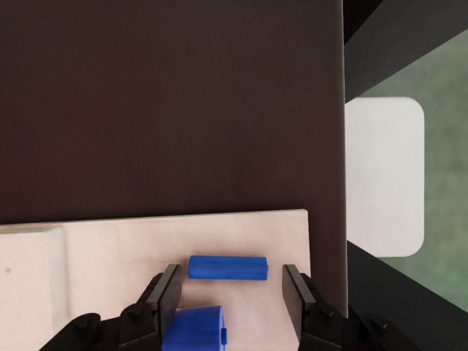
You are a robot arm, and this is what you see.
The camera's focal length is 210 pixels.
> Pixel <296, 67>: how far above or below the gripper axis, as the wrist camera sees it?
Up 14 cm
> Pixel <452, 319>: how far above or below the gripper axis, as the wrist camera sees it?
Down 13 cm
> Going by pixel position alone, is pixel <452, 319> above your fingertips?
No
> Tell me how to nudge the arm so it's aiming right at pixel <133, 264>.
Left 7 cm, up 0 cm
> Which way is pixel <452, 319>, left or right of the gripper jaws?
Right
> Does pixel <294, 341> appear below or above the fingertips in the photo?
Below
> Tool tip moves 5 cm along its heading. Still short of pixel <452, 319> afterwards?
Yes
